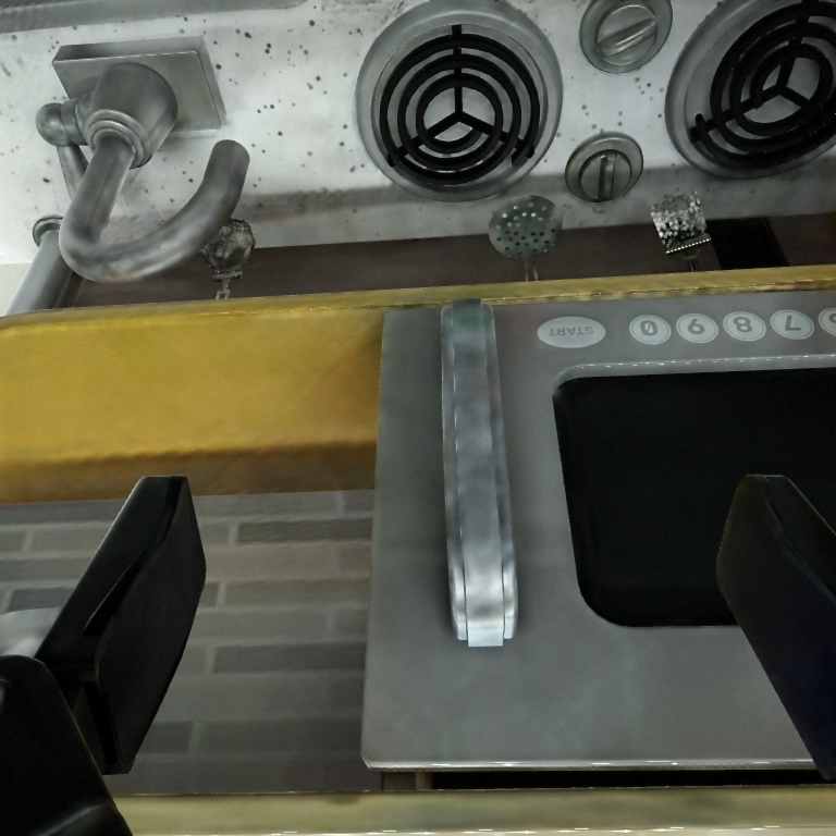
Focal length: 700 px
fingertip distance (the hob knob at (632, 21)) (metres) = 0.391
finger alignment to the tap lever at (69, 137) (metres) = left: 0.219 / up: 0.006
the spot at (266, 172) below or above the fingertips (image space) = above
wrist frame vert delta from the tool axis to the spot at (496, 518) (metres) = down: 0.040
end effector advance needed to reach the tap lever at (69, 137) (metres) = 0.350
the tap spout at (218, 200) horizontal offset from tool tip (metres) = left: 0.101
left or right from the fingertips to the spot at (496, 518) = right
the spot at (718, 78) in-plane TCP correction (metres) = right: 0.177 / up: 0.036
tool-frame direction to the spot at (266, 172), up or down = down
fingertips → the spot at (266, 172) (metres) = 0.434
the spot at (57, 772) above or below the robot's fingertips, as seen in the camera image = below
